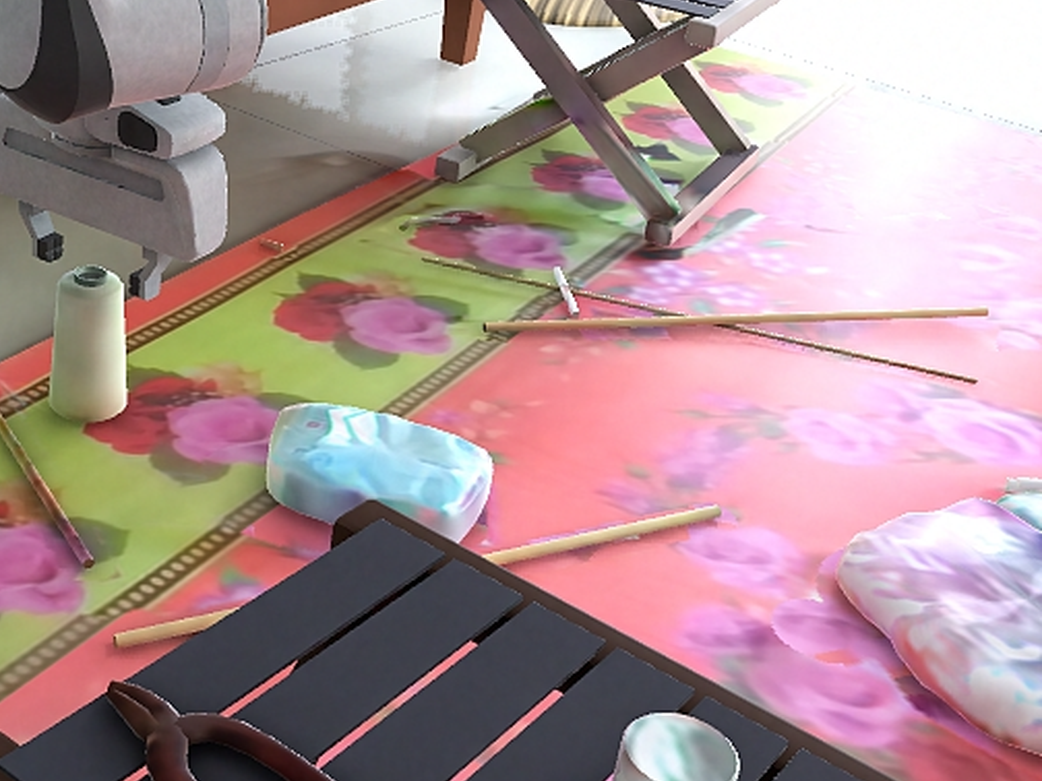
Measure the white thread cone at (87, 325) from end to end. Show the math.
Actual size ~ 11.5 cm
Opposite edges: (87, 267), (87, 420)
Apparent size = 420 - 267 = 153 px
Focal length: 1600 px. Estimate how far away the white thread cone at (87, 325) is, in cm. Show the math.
Depth = focal length * actual size / apparent size = 1600 * 11.5 / 153 = 120.3 cm
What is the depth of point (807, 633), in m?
1.060
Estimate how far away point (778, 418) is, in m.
1.311
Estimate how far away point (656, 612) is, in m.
1.062
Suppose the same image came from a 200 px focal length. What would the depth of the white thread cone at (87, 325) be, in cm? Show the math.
Depth = focal length * actual size / apparent size = 200 * 11.5 / 153 = 15.0 cm
